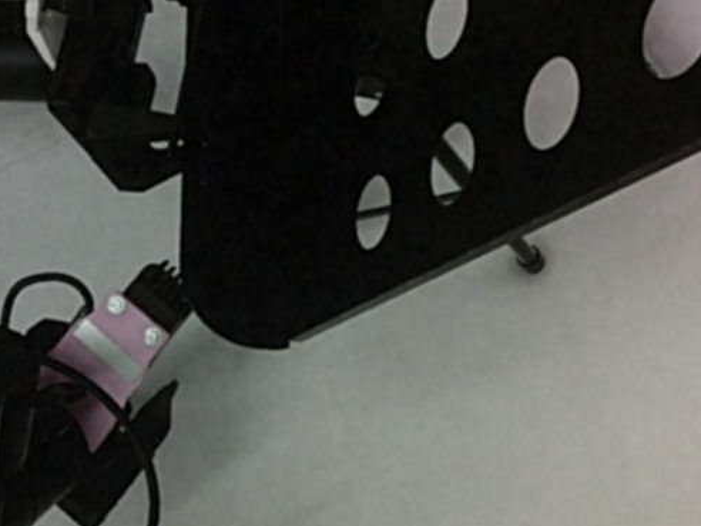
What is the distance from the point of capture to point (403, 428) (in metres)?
0.87

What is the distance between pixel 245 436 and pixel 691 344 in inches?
13.59

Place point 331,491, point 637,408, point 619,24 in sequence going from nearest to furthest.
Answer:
1. point 619,24
2. point 331,491
3. point 637,408

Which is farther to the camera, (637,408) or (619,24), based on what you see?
(637,408)

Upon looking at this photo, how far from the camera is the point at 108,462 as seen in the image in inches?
25.52

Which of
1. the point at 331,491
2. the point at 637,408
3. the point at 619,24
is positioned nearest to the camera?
the point at 619,24

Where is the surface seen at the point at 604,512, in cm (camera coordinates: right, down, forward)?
(18.1, 17.8, 88.3)

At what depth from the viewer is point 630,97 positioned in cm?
26.7

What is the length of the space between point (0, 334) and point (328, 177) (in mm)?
238

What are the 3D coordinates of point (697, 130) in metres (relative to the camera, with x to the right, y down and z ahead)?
(0.069, -0.026, 0.247)

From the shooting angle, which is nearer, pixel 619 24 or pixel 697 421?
pixel 619 24

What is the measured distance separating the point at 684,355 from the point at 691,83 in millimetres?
712

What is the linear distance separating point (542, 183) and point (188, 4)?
7.46 inches

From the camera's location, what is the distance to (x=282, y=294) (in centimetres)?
41.3

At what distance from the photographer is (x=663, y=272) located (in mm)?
949

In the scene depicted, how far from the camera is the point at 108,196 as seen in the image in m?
0.88

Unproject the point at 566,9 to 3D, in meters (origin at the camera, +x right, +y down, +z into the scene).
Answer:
(0.051, -0.060, 0.292)

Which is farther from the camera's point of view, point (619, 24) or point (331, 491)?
point (331, 491)

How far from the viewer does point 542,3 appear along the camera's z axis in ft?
0.99

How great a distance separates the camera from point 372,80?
64.4 centimetres

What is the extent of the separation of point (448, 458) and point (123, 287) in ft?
0.85

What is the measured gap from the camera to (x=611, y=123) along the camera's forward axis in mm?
272
